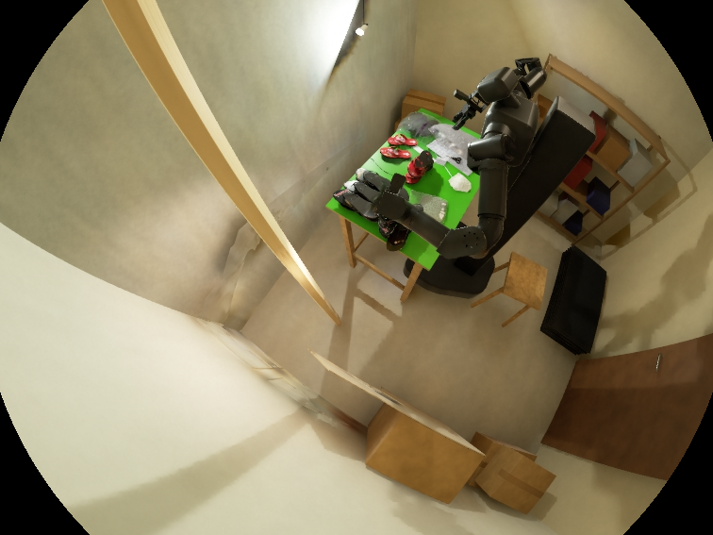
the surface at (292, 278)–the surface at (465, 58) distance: 7.8 feet
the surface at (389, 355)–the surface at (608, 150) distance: 7.5 feet
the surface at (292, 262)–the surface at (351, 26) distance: 4.6 feet
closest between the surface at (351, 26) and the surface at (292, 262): the surface at (292, 262)
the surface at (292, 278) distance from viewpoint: 6.7 feet
